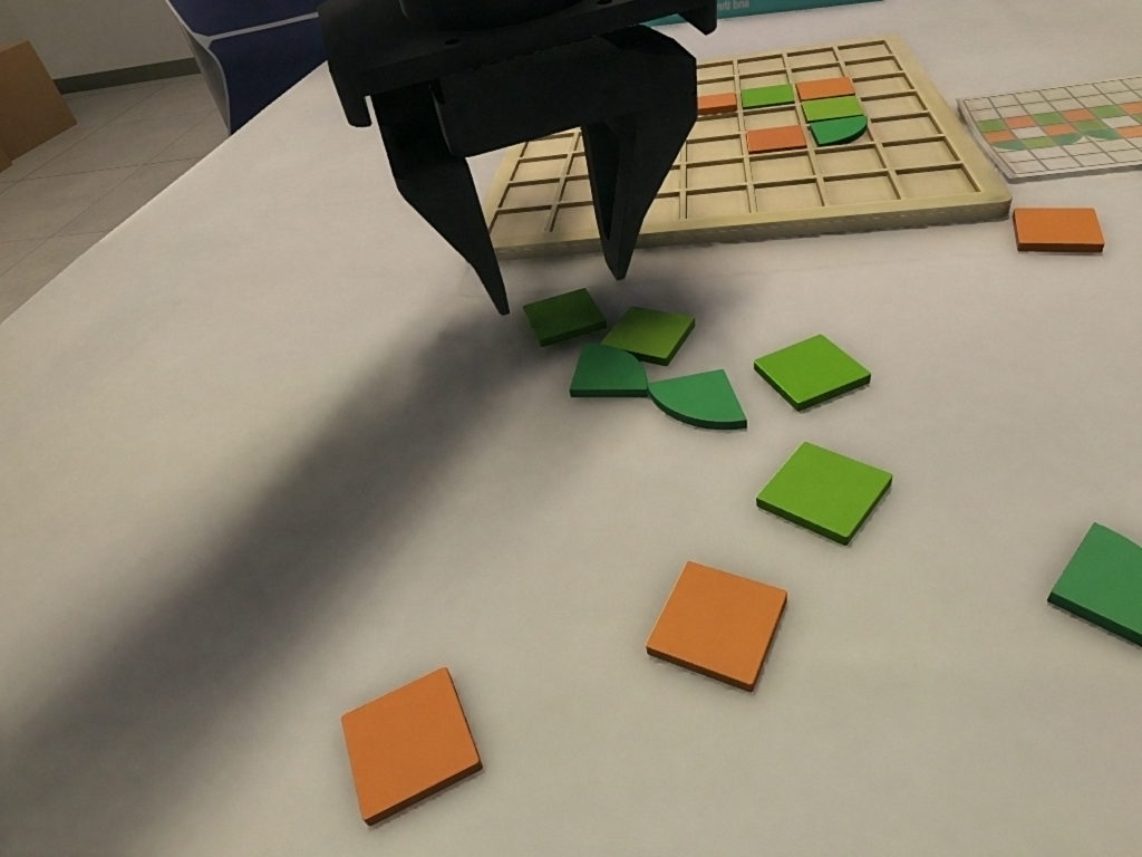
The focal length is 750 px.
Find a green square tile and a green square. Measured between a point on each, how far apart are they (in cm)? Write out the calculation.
Green square tile: at (845, 499), depth ~ 19.4 cm
Green square: at (557, 323), depth ~ 27.9 cm
Difference across the image ~ 9.6 cm
Depth difference = 27.9 - 19.4 = 8.5 cm
Distance = sqrt(difference across the image**2 + depth difference**2) = sqrt(9.6**2 + 8.5**2) = 12.8 cm
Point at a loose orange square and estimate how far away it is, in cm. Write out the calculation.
Location: (398, 761)
Edges: (352, 772), (466, 718)
Size in the image = sqrt((466 - 352)**2 + (772 - 718)**2) = 126 px
True size ~ 2.6 cm
Distance = focal length * true size / size in the image = 750 * 2.6 / 126 = 15.5 cm
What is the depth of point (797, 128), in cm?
36.2
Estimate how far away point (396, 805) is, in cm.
15.5
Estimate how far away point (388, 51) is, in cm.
18.7
